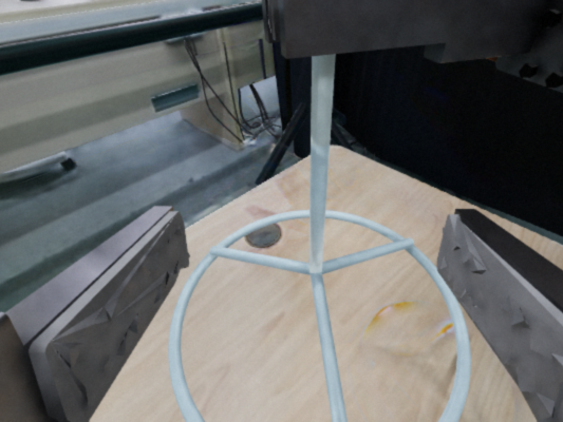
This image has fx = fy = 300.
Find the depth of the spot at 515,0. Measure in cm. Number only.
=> 6.8
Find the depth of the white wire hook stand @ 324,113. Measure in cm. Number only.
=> 8.7
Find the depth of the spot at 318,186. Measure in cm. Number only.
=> 10.4
